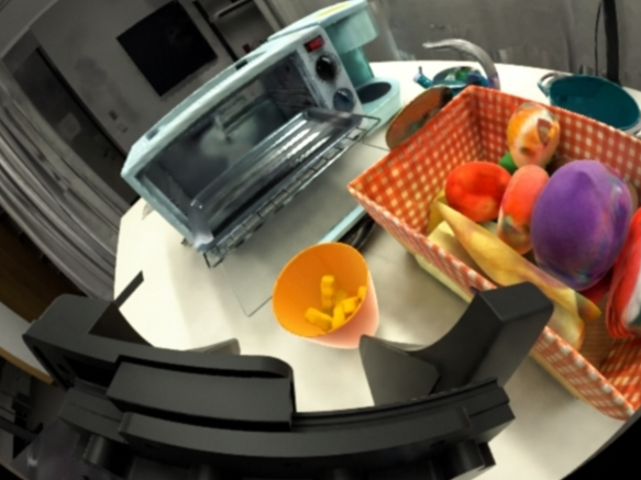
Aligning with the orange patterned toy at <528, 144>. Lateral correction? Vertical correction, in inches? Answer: right: 7.0 / up: 4.5
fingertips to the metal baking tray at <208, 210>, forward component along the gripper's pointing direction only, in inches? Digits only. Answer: 8.0
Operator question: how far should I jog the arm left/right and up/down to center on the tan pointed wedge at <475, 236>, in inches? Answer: right: 4.7 / up: 2.0
